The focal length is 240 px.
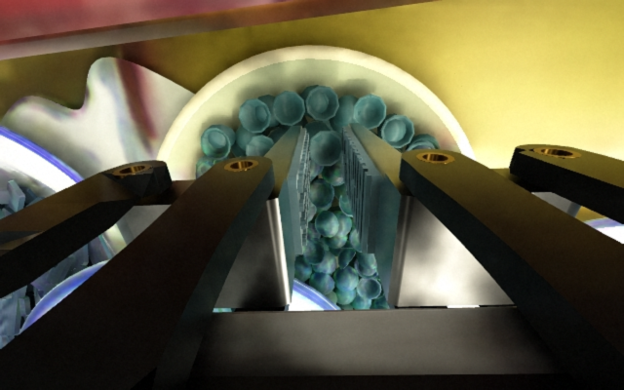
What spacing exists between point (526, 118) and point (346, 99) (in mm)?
107

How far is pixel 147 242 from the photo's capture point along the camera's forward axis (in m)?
0.023

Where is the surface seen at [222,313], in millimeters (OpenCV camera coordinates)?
(-8, 10, 21)

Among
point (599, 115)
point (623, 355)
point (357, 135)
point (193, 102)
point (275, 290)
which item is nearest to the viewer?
point (623, 355)

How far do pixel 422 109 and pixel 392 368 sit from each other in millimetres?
123

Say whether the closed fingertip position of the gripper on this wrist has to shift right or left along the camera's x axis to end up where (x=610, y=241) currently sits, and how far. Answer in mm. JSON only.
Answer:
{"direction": "right", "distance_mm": 19}

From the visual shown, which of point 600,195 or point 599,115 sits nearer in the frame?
point 600,195

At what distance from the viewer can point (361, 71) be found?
112 mm

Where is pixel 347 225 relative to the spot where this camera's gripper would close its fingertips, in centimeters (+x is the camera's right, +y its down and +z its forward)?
(1.4, 3.7, 3.2)

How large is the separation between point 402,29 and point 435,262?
0.422 ft

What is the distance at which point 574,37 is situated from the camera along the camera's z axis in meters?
0.124

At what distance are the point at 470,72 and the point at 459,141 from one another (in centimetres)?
4.4

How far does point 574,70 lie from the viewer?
12.9cm

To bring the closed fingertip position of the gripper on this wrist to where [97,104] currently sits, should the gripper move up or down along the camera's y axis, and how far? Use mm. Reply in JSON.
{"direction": "up", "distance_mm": 31}

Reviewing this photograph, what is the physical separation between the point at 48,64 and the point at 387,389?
208mm

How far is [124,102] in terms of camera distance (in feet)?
0.438

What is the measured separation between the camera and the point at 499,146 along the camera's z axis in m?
0.142

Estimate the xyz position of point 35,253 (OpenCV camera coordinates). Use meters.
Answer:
(-0.029, 0.006, 0.025)

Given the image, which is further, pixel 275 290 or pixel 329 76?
pixel 329 76

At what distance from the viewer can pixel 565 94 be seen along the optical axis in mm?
133

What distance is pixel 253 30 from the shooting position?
0.126 meters

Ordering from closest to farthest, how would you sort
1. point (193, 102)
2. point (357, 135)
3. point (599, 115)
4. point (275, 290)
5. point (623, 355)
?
point (623, 355), point (275, 290), point (357, 135), point (193, 102), point (599, 115)

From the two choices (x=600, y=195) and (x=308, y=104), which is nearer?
(x=600, y=195)

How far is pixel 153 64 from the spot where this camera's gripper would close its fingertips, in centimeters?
10.9

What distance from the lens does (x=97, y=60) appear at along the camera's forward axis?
12.7 centimetres

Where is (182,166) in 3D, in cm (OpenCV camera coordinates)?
(-7.1, -1.6, 13.1)
